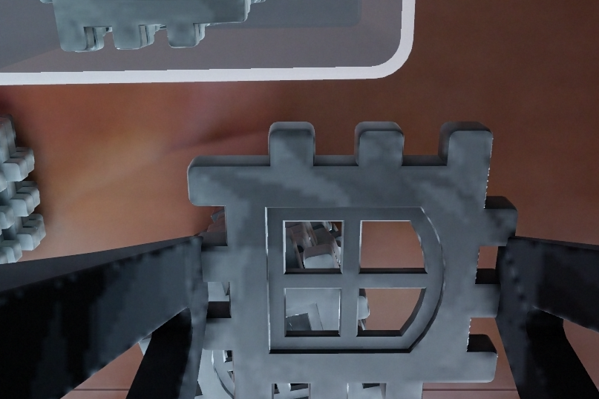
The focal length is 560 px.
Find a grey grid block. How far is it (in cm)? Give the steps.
Location: (413, 186)
Opposite edges: (201, 265), (477, 264)
Size in pixels = √((477 − 201)² + (265 − 264)²) = 276 px
Real size ≈ 4.6 cm
Distance from the camera = focal length × real size ÷ size in pixels = 560 × 4.6 ÷ 276 = 9.3 cm
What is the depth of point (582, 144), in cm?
21.4
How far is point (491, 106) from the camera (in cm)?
20.9
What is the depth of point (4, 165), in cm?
20.1
